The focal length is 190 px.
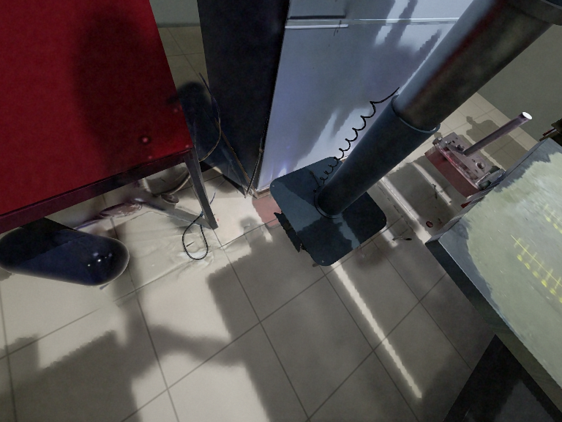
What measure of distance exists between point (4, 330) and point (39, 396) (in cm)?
30.6

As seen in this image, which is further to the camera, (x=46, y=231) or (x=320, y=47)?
(x=46, y=231)

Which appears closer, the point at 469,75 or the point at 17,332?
the point at 469,75

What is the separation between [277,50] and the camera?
50.8 cm

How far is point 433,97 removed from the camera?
1.412ft

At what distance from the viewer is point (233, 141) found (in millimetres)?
1193

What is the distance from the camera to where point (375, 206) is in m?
1.078

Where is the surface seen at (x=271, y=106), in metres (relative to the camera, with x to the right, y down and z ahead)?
(-0.032, -0.362, 0.646)

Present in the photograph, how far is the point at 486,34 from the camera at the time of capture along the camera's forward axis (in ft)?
1.091

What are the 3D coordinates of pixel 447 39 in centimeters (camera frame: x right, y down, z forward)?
(34.3, -35.4, 38.4)

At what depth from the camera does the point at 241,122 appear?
37.37 inches

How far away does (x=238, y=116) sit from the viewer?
0.952 metres

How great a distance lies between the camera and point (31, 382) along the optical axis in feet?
2.326

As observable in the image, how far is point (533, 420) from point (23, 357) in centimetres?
211.8

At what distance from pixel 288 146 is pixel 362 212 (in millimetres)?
544

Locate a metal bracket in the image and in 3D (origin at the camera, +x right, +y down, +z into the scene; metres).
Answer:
(448,154), at (0.294, -0.099, 0.326)

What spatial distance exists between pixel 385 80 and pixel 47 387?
1874 mm

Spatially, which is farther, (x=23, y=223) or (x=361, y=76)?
(x=361, y=76)
